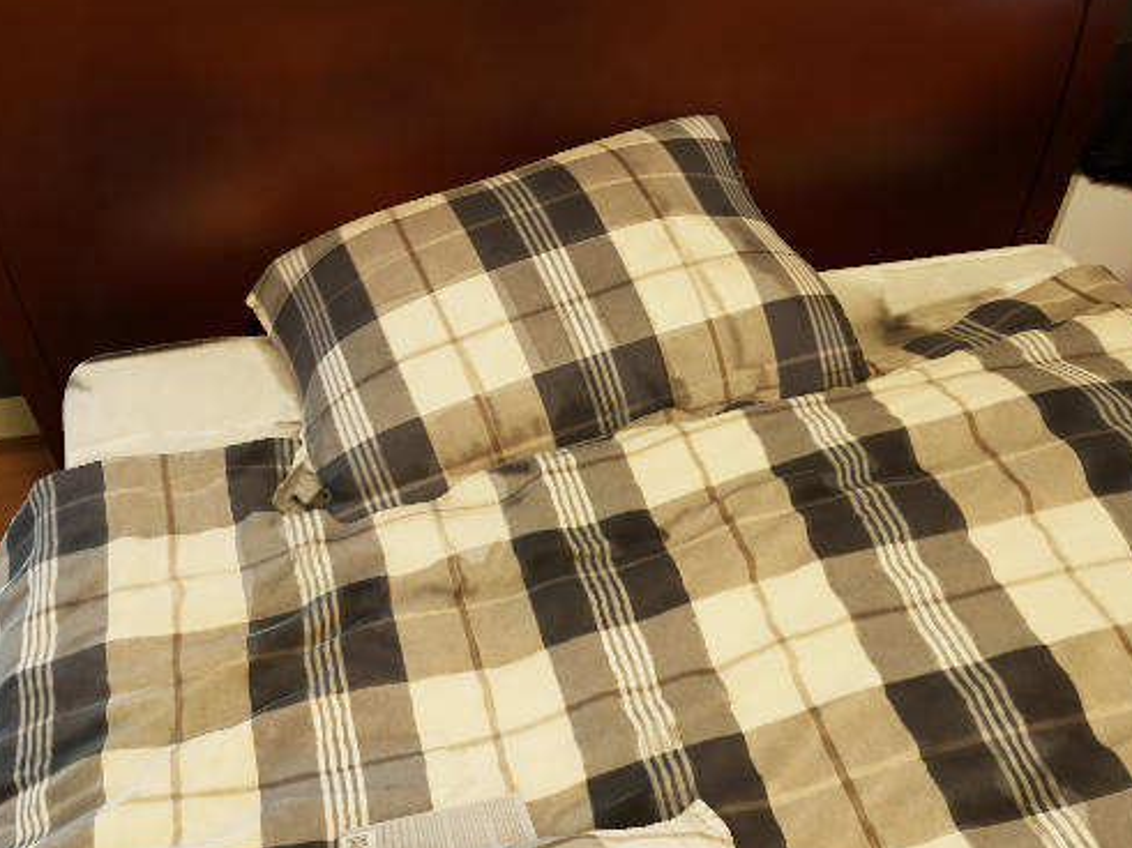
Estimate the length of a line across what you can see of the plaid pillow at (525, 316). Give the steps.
Physical span ≈ 66.1 cm
Edge pixels: (292, 381), (788, 245)
Span in the image = sqrt((788 - 292)^2 + (381 - 245)^2) = 514 px
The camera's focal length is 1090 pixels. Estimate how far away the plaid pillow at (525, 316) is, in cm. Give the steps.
Distance = focal length * physical span / span in the image = 1090 * 66.1 / 514 = 140.2 cm
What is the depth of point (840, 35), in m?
1.50
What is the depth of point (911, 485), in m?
1.16
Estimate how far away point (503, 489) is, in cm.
124.8
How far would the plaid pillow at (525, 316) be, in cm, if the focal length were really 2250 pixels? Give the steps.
Distance = focal length * physical span / span in the image = 2250 * 66.1 / 514 = 289.3 cm
